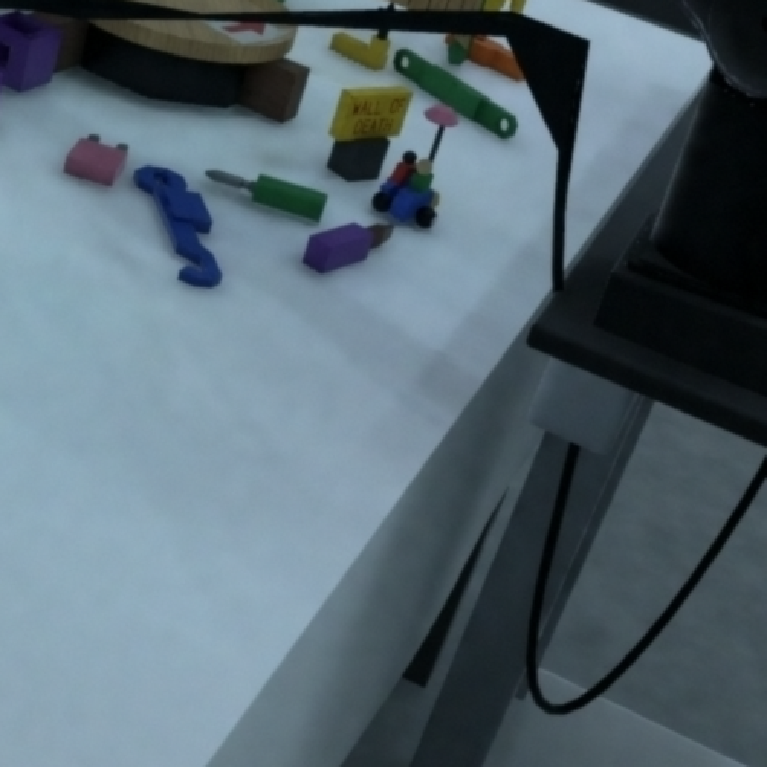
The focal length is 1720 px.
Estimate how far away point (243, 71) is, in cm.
113.7
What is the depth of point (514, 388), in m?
1.038
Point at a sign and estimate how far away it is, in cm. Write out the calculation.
Position in the image: (358, 115)
Opposite edges: (348, 181), (378, 87)
Apparent span = √((378 - 348)² + (181 - 87)²) = 99 px
Physical span ≈ 6.1 cm
Distance = focal length × physical span / apparent span = 1720 × 6.1 / 99 = 106.0 cm
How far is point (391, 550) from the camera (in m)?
0.824
